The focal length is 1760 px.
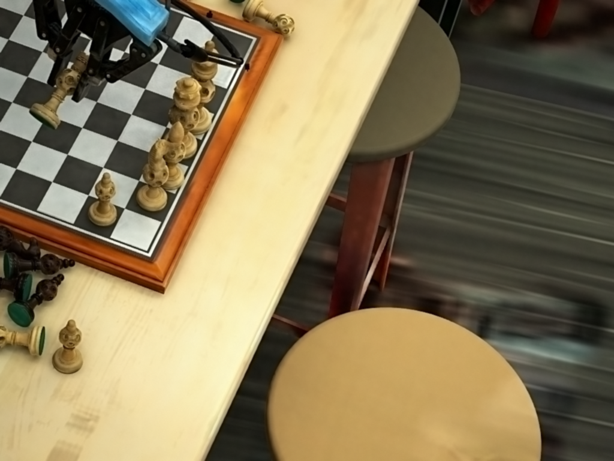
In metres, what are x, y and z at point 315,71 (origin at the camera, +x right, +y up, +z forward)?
(0.010, 0.179, 1.970)

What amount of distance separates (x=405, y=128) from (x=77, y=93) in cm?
77.5

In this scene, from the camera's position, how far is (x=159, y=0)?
1.967 meters

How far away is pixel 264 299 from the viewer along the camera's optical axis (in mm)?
1769

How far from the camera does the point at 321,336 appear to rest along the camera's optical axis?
2.147 m

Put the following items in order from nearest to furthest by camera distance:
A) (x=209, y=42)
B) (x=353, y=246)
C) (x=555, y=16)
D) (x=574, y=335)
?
1. (x=209, y=42)
2. (x=353, y=246)
3. (x=574, y=335)
4. (x=555, y=16)

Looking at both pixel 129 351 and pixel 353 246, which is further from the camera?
pixel 353 246

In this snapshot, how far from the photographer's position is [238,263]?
1.791m

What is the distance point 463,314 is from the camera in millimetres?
3002

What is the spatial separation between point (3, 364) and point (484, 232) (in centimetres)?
157.4

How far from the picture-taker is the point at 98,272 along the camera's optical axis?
1.755 meters

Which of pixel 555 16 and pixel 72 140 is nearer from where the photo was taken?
pixel 72 140

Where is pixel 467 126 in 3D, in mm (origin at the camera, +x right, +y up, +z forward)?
(299, 192, 3266)

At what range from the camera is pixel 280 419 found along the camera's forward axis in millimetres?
2065

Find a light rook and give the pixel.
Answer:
(71, 78)

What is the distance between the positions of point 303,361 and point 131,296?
423mm

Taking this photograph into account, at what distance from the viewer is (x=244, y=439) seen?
2780mm

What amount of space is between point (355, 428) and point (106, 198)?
0.500 meters
